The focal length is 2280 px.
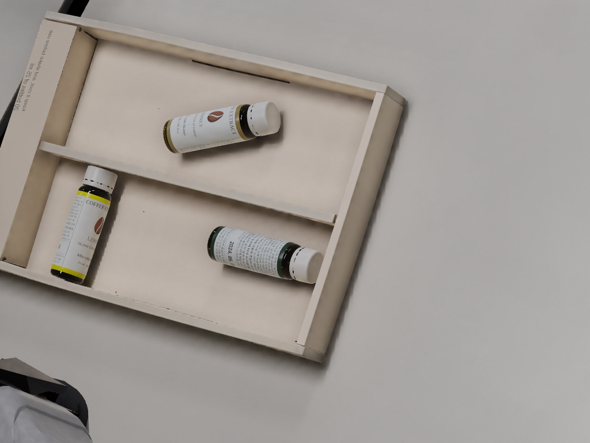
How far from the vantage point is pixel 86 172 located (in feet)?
5.079

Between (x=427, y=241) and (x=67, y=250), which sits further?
(x=67, y=250)

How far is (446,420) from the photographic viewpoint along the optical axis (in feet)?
4.579

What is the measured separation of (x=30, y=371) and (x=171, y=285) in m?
0.300

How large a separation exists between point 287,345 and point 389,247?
91mm

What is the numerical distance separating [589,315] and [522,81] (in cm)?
16.0

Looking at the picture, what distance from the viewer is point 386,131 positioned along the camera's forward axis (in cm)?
145.4

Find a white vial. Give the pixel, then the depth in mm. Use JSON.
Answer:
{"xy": [74, 259], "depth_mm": 1535}

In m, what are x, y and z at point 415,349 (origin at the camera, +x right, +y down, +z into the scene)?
(0.075, 0.079, 1.419)

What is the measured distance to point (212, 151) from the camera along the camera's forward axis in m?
1.529

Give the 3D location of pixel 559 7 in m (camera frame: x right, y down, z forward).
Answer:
(0.166, -0.134, 1.430)

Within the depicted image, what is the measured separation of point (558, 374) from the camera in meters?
1.367

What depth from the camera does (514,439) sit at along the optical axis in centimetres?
137.0

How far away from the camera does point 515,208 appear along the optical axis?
1.409 metres

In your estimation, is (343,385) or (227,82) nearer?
(343,385)

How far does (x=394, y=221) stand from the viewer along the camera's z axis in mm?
1449

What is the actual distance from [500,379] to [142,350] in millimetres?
263
